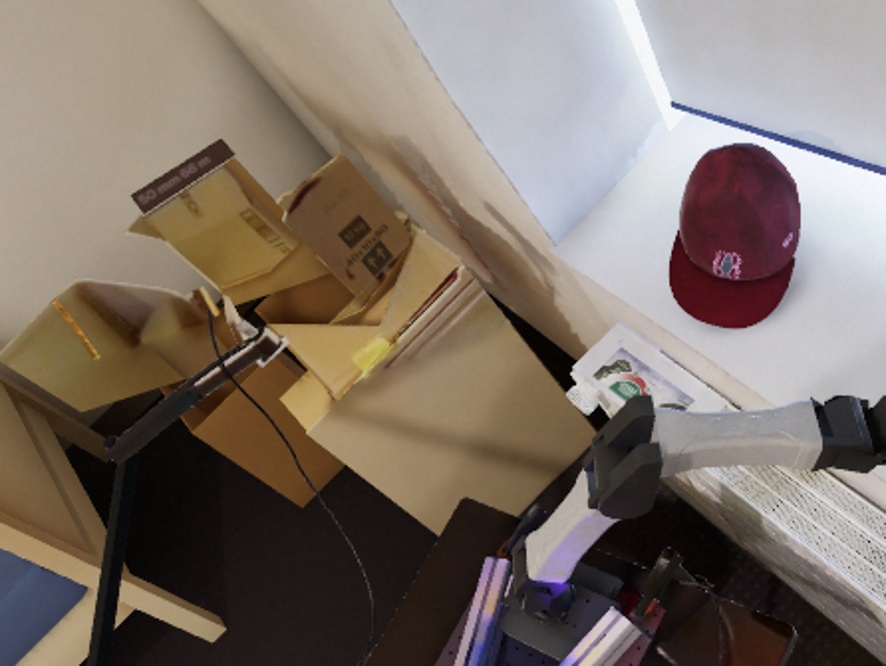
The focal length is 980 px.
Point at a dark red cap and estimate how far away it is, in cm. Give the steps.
Position in the image: (745, 275)
Edges: (719, 327), (756, 143)
Apparent size = √((756 − 719)² + (327 − 143)²) = 188 px
Physical size ≈ 28.2 cm
Depth = focal length × physical size / apparent size = 980 × 28.2 / 188 = 147.0 cm
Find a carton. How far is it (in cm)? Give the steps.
Position in the image: (356, 259)
Edges: (313, 250), (373, 191)
Apparent size = √((373 − 313)² + (250 − 191)²) = 84 px
Physical size ≈ 16.3 cm
Depth = focal length × physical size / apparent size = 980 × 16.3 / 84 = 190.2 cm
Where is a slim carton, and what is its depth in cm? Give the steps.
Position in the image: (501, 422)
Edges: (340, 461), (512, 325)
Apparent size = √((512 − 340)² + (461 − 325)²) = 219 px
Physical size ≈ 46.3 cm
Depth = focal length × physical size / apparent size = 980 × 46.3 / 219 = 207.2 cm
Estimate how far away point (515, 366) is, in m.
2.203
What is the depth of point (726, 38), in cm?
149.4
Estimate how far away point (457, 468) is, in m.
2.262
